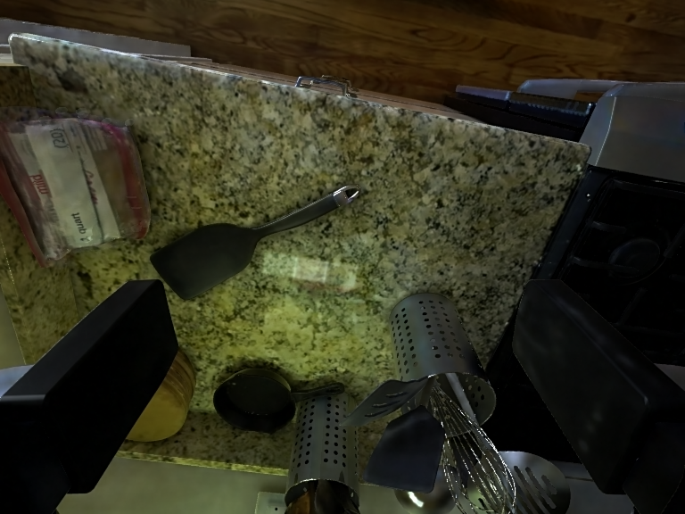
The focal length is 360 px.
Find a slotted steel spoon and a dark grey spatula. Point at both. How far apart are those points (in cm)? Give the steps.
Slotted steel spoon: at (530, 459), depth ≈ 43.7 cm
Dark grey spatula: at (406, 447), depth ≈ 40.0 cm
Offset in the image plane ≈ 16.2 cm
Depth offset = 43.7 − 40.0 = 3.7 cm
Distance = √(offset in the image plane² + depth offset²) = √(16.2² + 3.7²) = 16.6 cm
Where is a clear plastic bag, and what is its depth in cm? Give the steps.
Pixel: (103, 185)
Edge pixels: (55, 111), (92, 250)
Span in the image = √((92 − 55)² + (250 − 111)²) = 144 px
Actual span ≈ 17.7 cm
Distance = focal length × actual span / span in the image = 360 × 17.7 / 144 = 44.2 cm
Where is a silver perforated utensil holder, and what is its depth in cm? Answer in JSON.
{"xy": [298, 471], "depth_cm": 56.4}
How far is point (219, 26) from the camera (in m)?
1.199
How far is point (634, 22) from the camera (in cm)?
117.6
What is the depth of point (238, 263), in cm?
57.2
